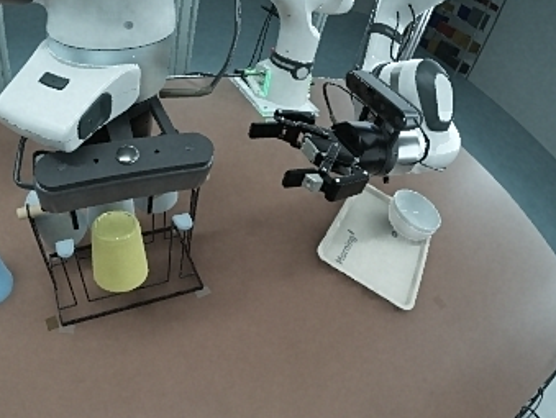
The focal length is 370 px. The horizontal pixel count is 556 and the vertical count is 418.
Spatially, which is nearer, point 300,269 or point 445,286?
point 300,269

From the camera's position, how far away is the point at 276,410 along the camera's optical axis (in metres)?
0.446

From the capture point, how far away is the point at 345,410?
47.1cm

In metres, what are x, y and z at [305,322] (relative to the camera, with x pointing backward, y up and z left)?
(-0.564, -0.179, -0.047)

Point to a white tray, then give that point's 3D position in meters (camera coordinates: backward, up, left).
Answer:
(376, 259), at (-0.704, -0.096, -0.197)

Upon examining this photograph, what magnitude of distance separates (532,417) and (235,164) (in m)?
0.851

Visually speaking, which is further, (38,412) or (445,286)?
(445,286)

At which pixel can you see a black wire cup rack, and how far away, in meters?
(61,248), 0.357 meters

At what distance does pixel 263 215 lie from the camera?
0.711m

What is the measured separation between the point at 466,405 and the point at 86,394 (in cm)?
62.0

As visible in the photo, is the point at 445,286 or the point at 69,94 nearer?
the point at 69,94

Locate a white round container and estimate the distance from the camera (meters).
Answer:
[422, 220], 0.811 meters

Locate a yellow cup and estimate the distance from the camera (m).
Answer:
(112, 251), 0.383 m

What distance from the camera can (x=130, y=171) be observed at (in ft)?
0.688

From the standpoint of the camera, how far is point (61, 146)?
0.590 feet

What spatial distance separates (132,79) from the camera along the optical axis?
0.676 feet

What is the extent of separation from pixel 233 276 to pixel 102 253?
25.1 centimetres

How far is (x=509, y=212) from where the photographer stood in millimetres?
1059

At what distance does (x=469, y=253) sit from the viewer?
0.827 meters

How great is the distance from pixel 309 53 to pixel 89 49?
2.796 ft

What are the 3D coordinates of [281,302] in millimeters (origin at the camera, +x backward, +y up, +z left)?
(-578, -151, -7)
